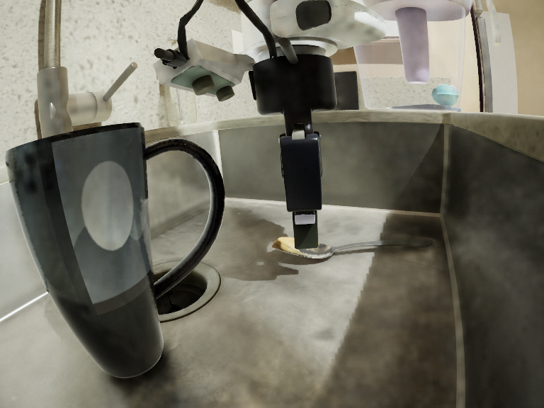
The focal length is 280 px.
camera-to-faucet handle at pixel (100,117) distance:
35.2 centimetres.
distance the black mug at pixel (95,278) to the spoon at pixel (282,242):
20.7 centimetres.
camera depth of the surface at (49,239):
10.5 centimetres.
estimated depth of the spoon at pixel (282,242):
30.0 centimetres.
distance from camera to the black mug at pixel (95,278):
11.9 centimetres.
the surface at (422,124) distance from viewpoint:
33.3 centimetres.
viewer distance to the surface at (312,250):
30.7 centimetres.
the surface at (449,126) z distance from camera:
30.8 centimetres.
